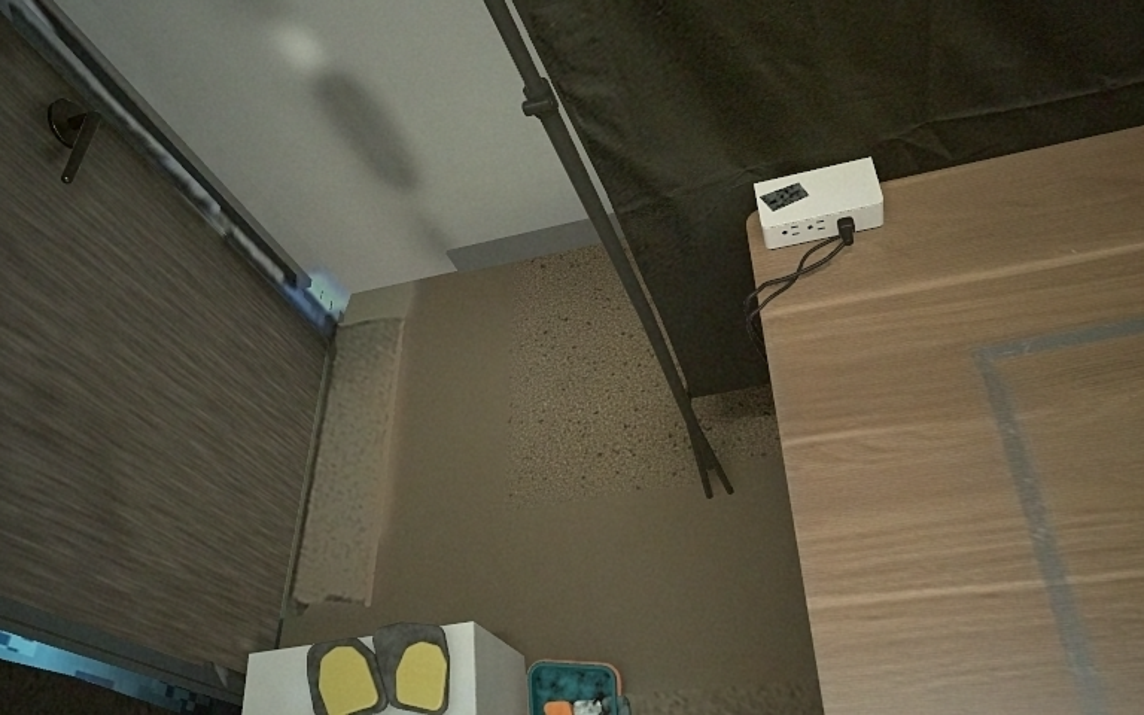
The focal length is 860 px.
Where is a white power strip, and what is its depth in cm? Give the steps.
Pixel: (800, 213)
Edge pixels: (761, 223), (883, 195)
Apparent span = sqrt((883 - 761)^2 + (223 - 195)^2) = 125 px
Real span ≈ 14.0 cm
Distance = focal length * real span / apparent span = 860 * 14.0 / 125 = 96.3 cm
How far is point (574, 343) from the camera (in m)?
2.152
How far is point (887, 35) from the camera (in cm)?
87.0
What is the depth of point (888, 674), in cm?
76.6
